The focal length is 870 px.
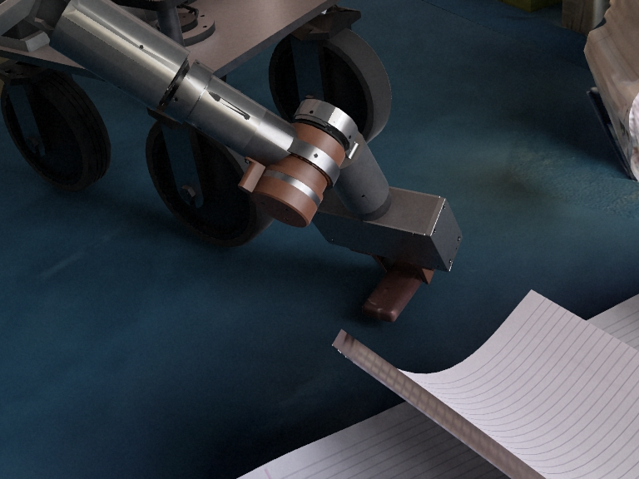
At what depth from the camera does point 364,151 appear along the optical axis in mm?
782

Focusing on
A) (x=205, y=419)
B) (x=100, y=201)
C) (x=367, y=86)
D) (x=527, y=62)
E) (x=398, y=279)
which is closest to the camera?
(x=205, y=419)

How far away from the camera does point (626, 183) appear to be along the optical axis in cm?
113.1

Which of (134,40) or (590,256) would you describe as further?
(590,256)

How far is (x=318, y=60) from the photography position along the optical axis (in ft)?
3.797

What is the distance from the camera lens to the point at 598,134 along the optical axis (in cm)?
123.6

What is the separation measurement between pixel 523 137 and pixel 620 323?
1.681 ft

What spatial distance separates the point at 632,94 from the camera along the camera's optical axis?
108.7 cm

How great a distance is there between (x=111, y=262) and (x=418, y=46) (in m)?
0.720

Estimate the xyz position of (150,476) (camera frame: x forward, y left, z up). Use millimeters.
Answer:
(830, 163, -227)

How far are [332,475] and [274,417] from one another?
20.1 centimetres

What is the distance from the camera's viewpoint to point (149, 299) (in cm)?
105.4

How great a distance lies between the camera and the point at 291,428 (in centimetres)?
85.8

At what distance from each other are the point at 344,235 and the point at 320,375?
14.9cm

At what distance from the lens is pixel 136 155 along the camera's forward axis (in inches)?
53.50

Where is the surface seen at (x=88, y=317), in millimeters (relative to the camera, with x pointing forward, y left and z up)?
(1040, 279, -94)

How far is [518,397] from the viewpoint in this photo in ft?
2.392

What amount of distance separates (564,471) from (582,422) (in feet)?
0.194

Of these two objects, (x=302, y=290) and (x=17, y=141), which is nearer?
(x=302, y=290)

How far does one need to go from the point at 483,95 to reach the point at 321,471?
33.15 inches

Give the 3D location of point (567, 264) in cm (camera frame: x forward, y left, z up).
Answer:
(101.4, -28.5, -2.8)

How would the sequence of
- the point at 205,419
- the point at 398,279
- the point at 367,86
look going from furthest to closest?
the point at 367,86 > the point at 398,279 > the point at 205,419

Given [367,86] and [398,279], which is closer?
[398,279]
